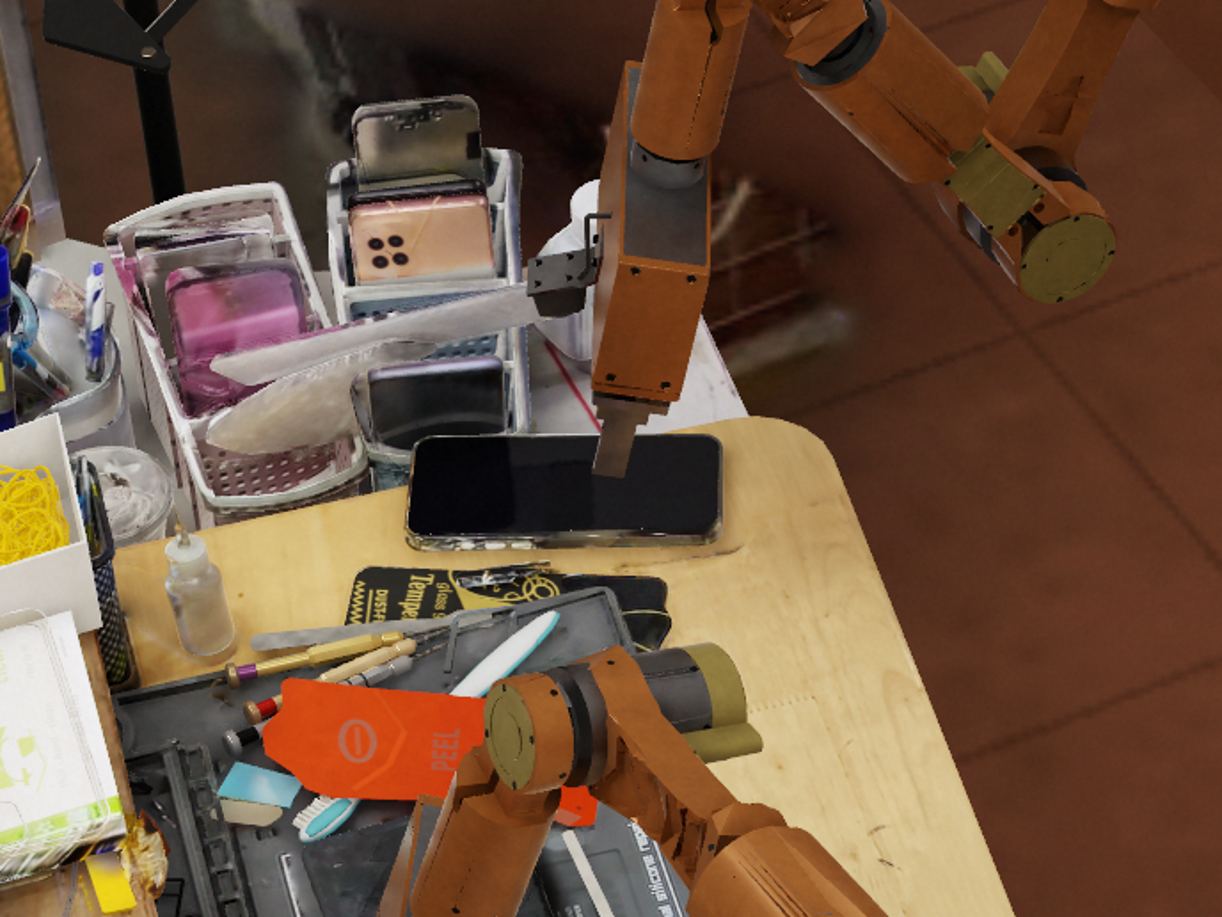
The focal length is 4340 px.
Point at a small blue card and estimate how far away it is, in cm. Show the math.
Location: (242, 786)
Edge pixels: (225, 778), (296, 796)
Span in the image = sqrt((296 - 225)^2 + (796 - 778)^2) = 73 px
Physical span: about 3.8 cm
Depth = focal length * physical span / span in the image = 4340 * 3.8 / 73 = 225.9 cm
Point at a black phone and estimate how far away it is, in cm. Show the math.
Location: (471, 516)
Edge pixels: (407, 494), (722, 490)
Span in the image = sqrt((722 - 407)^2 + (494 - 490)^2) = 315 px
Physical span: about 16.6 cm
Depth = focal length * physical span / span in the image = 4340 * 16.6 / 315 = 228.7 cm
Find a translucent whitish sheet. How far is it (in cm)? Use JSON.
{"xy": [304, 377], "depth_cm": 226.9}
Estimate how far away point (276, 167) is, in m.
3.77
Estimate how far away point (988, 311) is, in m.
3.58
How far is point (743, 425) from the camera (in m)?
2.32
